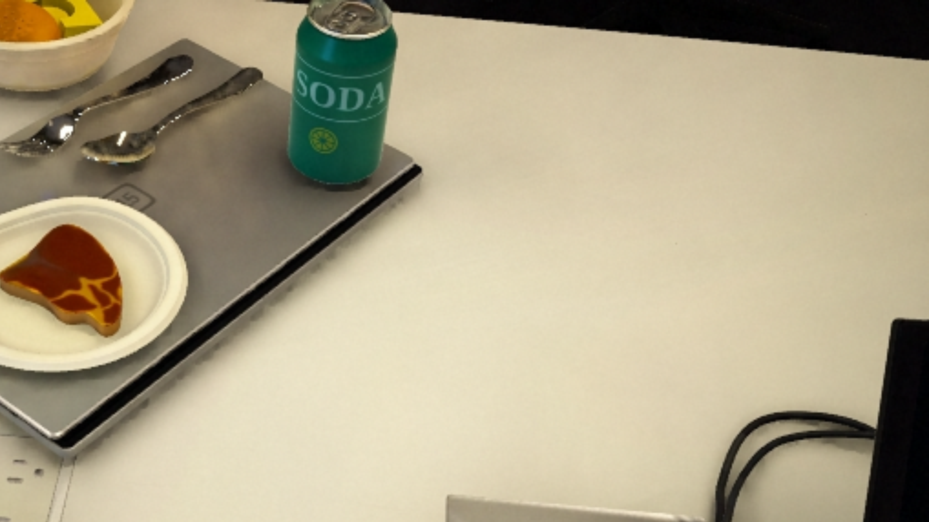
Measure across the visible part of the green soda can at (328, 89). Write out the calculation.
True size ≈ 6.4 cm
Endpoints: (292, 87), (390, 94)
Size in pixels = √((390 - 292)² + (94 - 87)²) = 98 px
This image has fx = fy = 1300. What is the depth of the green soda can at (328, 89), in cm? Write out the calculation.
Distance from the camera = focal length × true size / size in pixels = 1300 × 6.4 / 98 = 84.9 cm
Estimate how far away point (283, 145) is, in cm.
92.0
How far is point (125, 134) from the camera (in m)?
0.903
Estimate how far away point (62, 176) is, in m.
0.874
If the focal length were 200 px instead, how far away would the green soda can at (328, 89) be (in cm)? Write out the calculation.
Distance from the camera = focal length × true size / size in pixels = 200 × 6.4 / 98 = 13.1 cm
